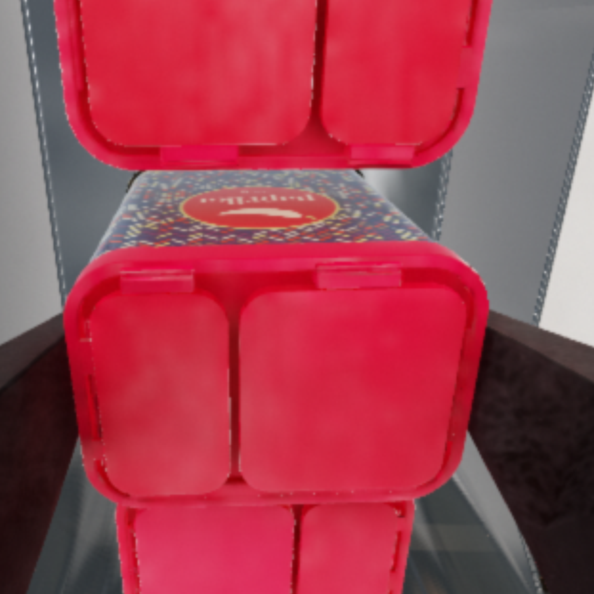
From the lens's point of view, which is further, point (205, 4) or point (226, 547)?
point (226, 547)

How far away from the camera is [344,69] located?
8.6cm

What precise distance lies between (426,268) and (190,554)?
8.4cm

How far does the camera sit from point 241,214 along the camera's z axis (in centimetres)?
11.0

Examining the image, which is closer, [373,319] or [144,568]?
[373,319]

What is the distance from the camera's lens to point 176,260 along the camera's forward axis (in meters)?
0.081

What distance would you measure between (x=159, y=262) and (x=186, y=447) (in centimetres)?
3.2

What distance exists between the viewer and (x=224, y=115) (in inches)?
3.40

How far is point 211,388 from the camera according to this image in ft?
0.290

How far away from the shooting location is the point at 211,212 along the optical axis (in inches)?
4.36

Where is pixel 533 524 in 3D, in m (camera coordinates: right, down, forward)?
(0.034, 0.033, 0.089)

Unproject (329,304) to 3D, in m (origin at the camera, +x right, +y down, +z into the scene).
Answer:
(0.004, 0.001, 0.085)

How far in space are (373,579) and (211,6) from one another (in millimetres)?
124

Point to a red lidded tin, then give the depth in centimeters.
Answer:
(350, 371), 9.1 centimeters

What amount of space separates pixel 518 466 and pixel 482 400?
0.012 metres

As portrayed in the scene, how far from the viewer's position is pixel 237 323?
8.9cm

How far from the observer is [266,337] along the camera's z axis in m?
0.086
